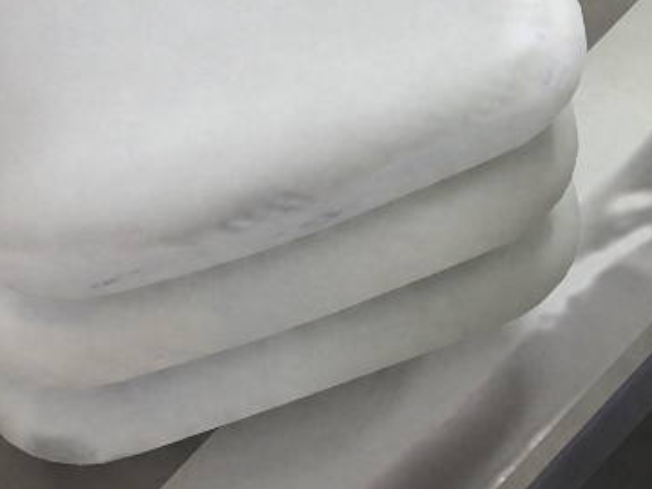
[request] distance camera the spot at [232, 210]
[centimetres]
[reply] 136
[request] Now find how far the spot at [522, 268] is from the spot at [343, 31]. [centimetres]
[reply] 12
[request] From the spot at [163, 138], how far is the spot at [223, 283], in centimetres?
[reply] 6
[request] Give the depth of the spot at [218, 131] relative to the camera. [centimetres]
[reply] 137
